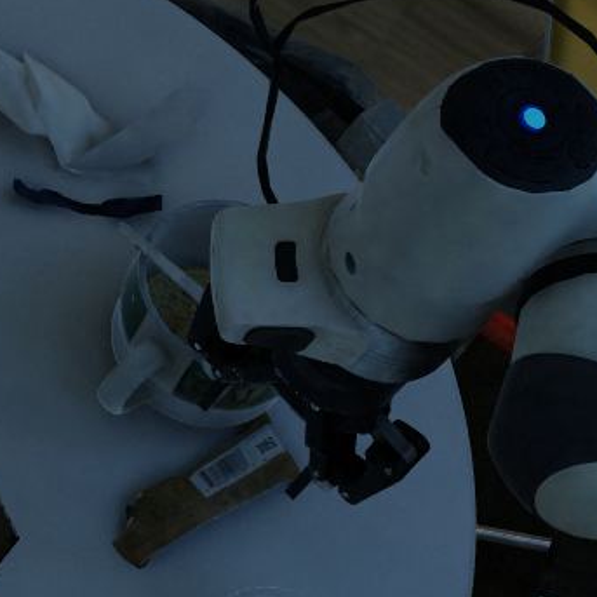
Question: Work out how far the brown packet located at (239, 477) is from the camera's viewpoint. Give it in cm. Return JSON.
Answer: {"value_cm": 133}

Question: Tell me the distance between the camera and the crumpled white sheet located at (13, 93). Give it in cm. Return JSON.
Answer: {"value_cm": 139}

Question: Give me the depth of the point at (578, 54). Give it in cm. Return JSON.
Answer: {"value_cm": 206}

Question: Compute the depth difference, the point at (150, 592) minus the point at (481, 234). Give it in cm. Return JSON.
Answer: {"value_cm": 33}

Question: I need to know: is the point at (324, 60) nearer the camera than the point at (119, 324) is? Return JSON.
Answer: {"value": false}

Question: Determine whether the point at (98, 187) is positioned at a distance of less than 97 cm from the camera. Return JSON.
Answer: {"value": false}

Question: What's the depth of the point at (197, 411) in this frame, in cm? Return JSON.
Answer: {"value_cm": 132}

